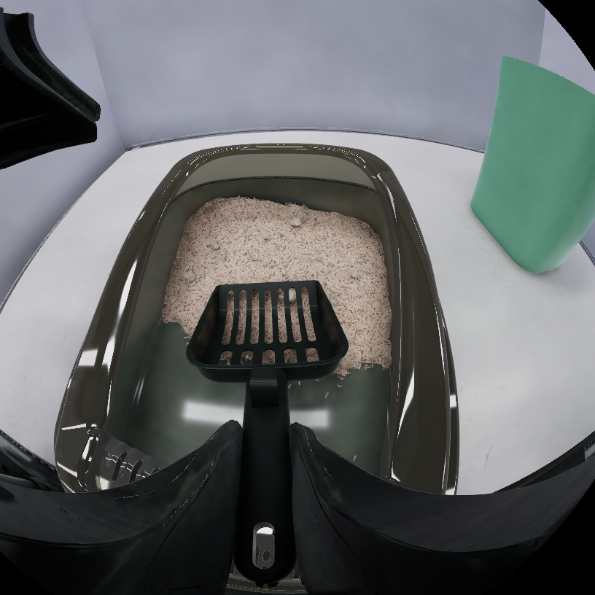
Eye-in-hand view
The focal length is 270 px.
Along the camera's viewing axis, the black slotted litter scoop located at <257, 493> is 8 centimetres out.
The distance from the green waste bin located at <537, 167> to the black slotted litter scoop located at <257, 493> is 41 centimetres.
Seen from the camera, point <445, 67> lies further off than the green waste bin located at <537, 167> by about 20 centimetres.
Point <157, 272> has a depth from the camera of 24 centimetres.
